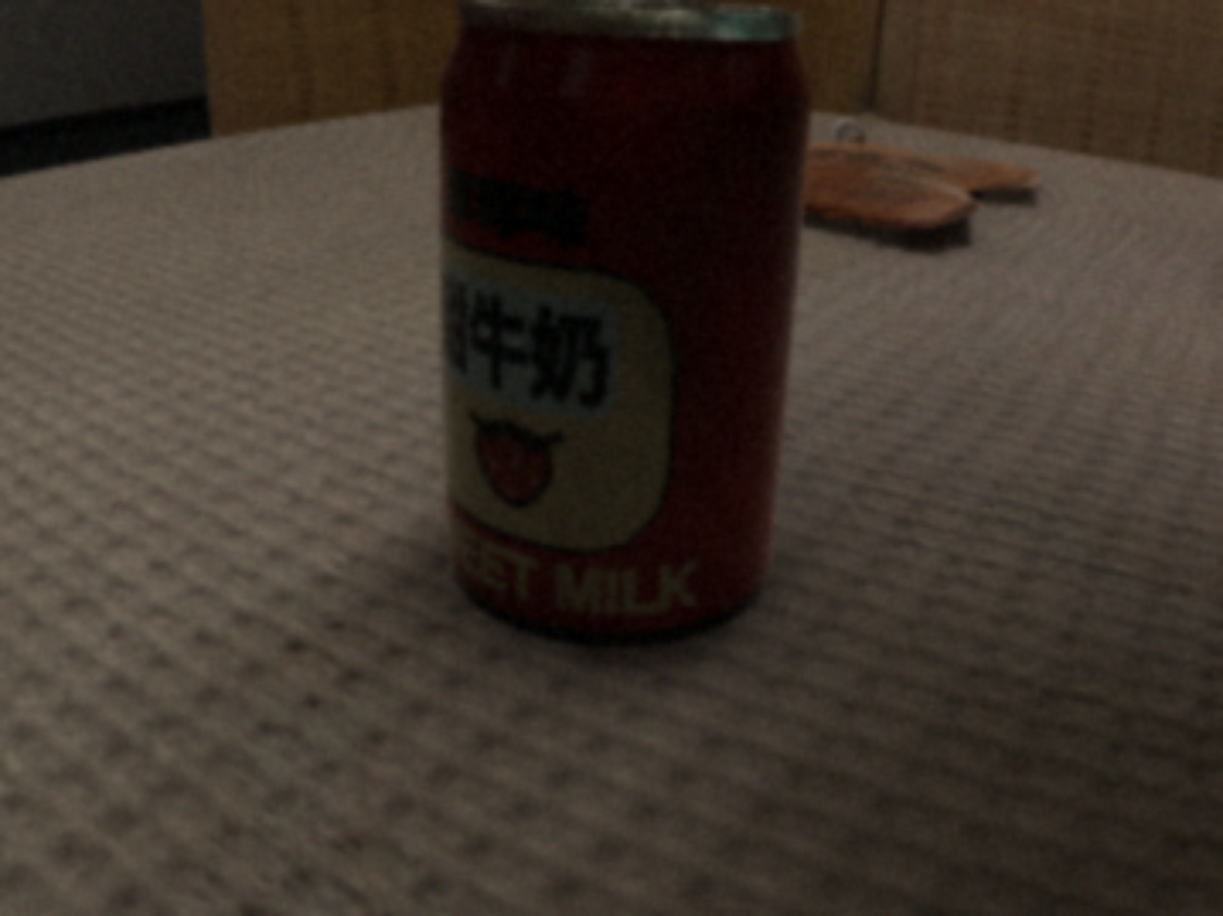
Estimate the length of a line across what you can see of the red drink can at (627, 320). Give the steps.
Physical span ≈ 4.9 cm
Opposite edges: (440, 320), (793, 320)
Apparent span = 793 − 440 = 353 px
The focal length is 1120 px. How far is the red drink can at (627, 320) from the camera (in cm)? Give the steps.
Depth = focal length × physical span ÷ apparent span = 1120 × 4.9 ÷ 353 = 15.5 cm
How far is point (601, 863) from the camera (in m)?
0.115
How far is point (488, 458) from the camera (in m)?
0.150
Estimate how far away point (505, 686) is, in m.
0.145
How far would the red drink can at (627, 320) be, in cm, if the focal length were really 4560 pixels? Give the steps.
Depth = focal length × physical span ÷ apparent span = 4560 × 4.9 ÷ 353 = 63.3 cm
